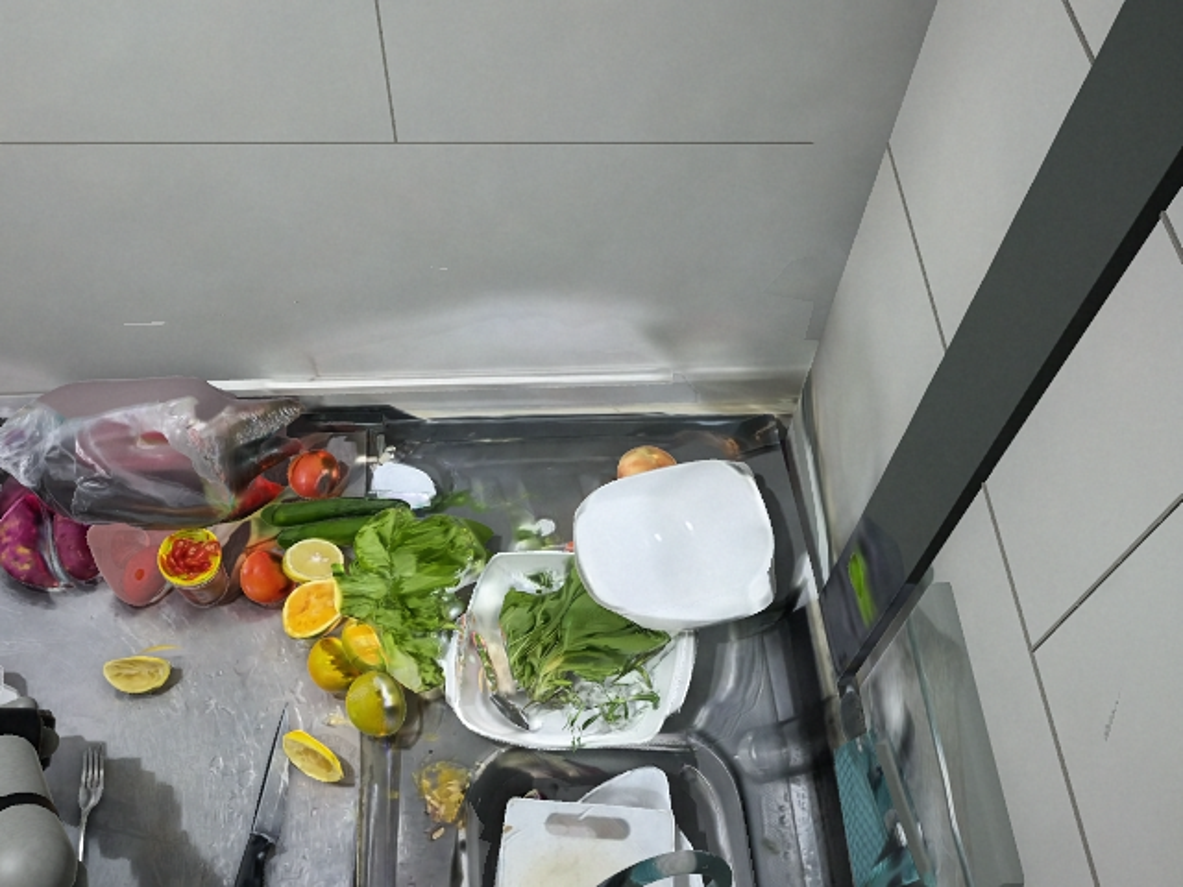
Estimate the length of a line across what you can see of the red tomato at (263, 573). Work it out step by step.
Actual span: about 7.0 cm
Opposite edges: (253, 552), (277, 603)
Span in the image = sqrt((277 - 253)^2 + (603 - 552)^2) = 56 px
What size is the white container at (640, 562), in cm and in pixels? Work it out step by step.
Actual span: about 24.8 cm
Opposite edges: (576, 568), (772, 529)
Span in the image = sqrt((772 - 576)^2 + (568 - 529)^2) = 200 px
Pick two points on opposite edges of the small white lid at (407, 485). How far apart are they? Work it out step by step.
Actual span: about 9.0 cm
Opposite edges: (373, 472), (434, 496)
Span in the image = sqrt((434 - 373)^2 + (496 - 472)^2) = 66 px
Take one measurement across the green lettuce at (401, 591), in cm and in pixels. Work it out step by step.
Actual span: about 17.9 cm
Opposite edges: (381, 653), (427, 515)
Span in the image = sqrt((427 - 381)^2 + (653 - 515)^2) = 145 px
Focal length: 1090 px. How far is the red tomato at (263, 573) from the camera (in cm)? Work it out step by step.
Distance from the camera = focal length * actual span / span in the image = 1090 * 7.0 / 56 = 136.2 cm
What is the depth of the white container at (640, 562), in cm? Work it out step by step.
Distance from the camera = focal length * actual span / span in the image = 1090 * 24.8 / 200 = 135.2 cm
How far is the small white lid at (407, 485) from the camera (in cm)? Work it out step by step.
Distance from the camera = focal length * actual span / span in the image = 1090 * 9.0 / 66 = 148.6 cm
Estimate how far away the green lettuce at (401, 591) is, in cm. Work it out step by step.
Distance from the camera = focal length * actual span / span in the image = 1090 * 17.9 / 145 = 134.6 cm
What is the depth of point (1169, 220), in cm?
64.0
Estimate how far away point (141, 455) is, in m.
1.276
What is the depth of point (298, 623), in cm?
130.7
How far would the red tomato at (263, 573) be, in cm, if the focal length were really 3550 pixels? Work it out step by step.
Distance from the camera = focal length * actual span / span in the image = 3550 * 7.0 / 56 = 443.8 cm
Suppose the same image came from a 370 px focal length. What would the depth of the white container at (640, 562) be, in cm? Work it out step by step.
Distance from the camera = focal length * actual span / span in the image = 370 * 24.8 / 200 = 45.9 cm
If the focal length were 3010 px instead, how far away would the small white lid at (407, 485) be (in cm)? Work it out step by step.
Distance from the camera = focal length * actual span / span in the image = 3010 * 9.0 / 66 = 410.5 cm
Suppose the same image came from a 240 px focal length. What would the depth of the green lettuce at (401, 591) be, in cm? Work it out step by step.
Distance from the camera = focal length * actual span / span in the image = 240 * 17.9 / 145 = 29.6 cm
